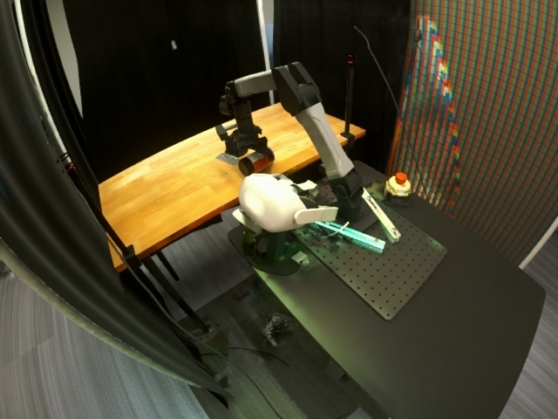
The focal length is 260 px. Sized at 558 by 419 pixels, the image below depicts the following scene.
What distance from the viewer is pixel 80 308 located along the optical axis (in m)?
0.317

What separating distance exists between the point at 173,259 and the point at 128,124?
100.8 cm

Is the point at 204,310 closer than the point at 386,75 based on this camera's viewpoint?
No

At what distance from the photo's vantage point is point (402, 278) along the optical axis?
59.1 cm

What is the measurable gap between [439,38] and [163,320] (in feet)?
6.103

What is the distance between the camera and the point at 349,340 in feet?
1.669

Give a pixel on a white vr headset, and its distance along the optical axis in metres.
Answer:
(264,208), 0.536 metres

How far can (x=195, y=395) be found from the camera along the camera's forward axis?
1.069m

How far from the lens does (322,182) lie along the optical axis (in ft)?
3.001

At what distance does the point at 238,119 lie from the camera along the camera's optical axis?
2.627 feet

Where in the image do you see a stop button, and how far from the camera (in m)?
(393, 188), 0.768 m

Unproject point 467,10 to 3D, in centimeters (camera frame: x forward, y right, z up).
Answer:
(61.2, 76.6, 80.5)

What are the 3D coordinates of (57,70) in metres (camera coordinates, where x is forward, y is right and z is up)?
(0.840, -1.152, 0.725)

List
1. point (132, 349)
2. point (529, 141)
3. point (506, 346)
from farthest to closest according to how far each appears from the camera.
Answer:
point (529, 141), point (132, 349), point (506, 346)

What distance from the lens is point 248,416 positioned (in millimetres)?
989

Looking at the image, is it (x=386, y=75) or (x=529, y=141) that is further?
(x=386, y=75)

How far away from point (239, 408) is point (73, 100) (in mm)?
1804

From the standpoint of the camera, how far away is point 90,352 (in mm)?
1202

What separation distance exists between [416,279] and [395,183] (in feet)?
1.086
